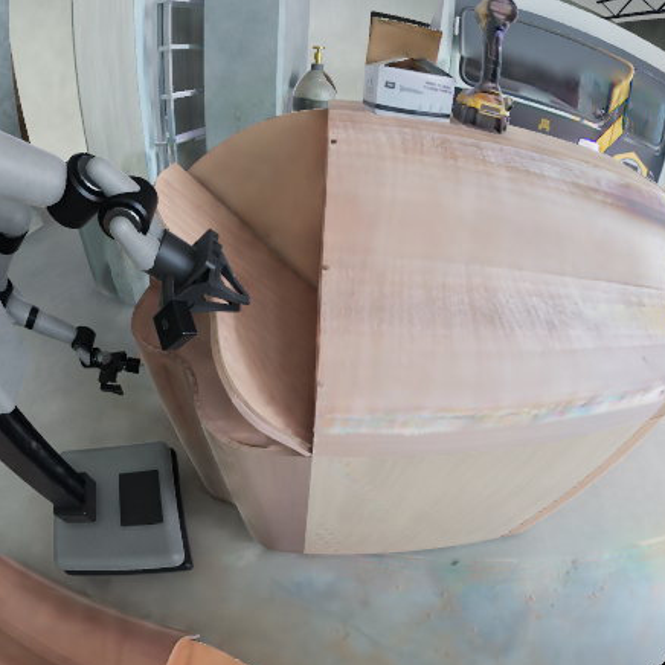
(1) Camera-to-grey aluminium ladder near (162, 90) range?
Solution: 128.2 cm
(2) How much larger is the depth of the spot at (316, 215) than that of the white cardboard box near (418, 81)?
Solution: 23.0 cm
(3) Say how far the spot at (501, 350) is from the grey aluminium ladder near (162, 90).
Solution: 181.6 cm
(4) Let me know the depth of the spot at (386, 133).
Solution: 42.4 cm
(5) What's the distance to the spot at (189, 330) from the camera position?
Solution: 32.6 cm
